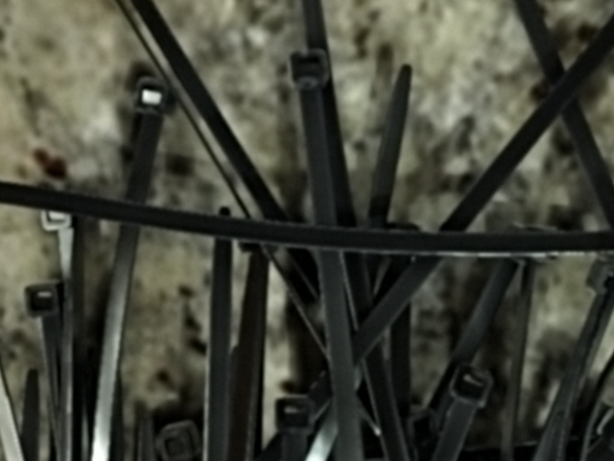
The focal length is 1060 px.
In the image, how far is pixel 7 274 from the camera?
0.223m

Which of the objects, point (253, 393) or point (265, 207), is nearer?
point (253, 393)

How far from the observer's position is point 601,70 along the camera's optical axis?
0.228m

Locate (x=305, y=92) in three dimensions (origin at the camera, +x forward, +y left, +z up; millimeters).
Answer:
(210, 0, 27)

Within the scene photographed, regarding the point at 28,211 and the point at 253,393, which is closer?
the point at 253,393

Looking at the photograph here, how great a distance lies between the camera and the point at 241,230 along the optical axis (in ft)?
0.673

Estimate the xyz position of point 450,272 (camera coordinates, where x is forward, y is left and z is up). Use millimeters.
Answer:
(230, -31, -9)

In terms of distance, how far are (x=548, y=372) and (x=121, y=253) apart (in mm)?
95

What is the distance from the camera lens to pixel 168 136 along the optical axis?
222 millimetres

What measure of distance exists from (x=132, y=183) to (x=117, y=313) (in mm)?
27

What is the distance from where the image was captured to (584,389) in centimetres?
23.5

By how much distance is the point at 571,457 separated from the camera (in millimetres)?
236

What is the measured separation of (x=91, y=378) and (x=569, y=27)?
0.126m

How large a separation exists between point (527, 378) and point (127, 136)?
3.95 inches

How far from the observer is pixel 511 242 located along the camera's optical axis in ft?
0.687

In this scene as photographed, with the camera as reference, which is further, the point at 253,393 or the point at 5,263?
the point at 5,263

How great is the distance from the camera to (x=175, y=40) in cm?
21.6
